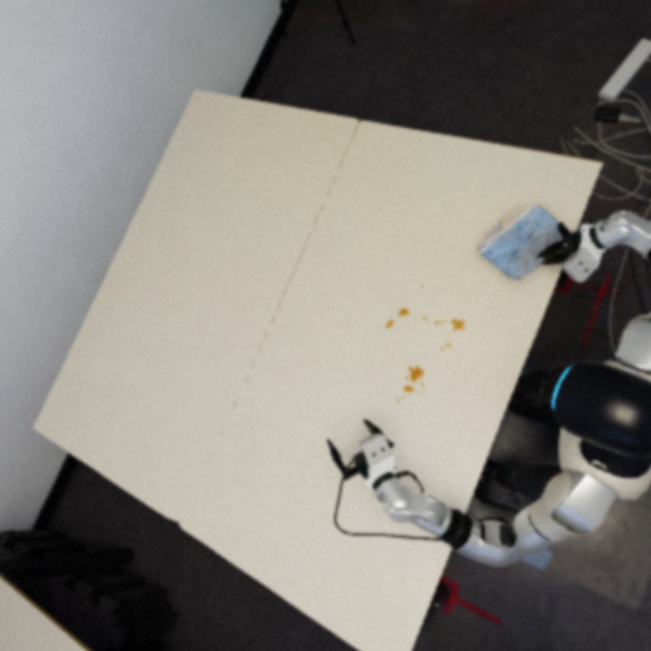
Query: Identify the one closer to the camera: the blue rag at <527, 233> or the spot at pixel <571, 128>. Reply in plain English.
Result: The blue rag at <527, 233> is nearer.
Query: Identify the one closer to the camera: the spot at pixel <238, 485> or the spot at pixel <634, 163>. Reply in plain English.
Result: The spot at pixel <238, 485> is nearer.
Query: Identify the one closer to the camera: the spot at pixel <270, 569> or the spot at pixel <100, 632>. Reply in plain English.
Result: The spot at pixel <270, 569> is nearer.
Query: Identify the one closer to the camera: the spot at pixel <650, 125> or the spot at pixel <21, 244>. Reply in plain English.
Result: The spot at pixel <21, 244> is nearer.
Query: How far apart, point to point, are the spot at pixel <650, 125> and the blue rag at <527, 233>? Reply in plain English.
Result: Approximately 113 cm.
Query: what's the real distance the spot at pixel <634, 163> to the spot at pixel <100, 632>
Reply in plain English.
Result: I'd say 241 cm.
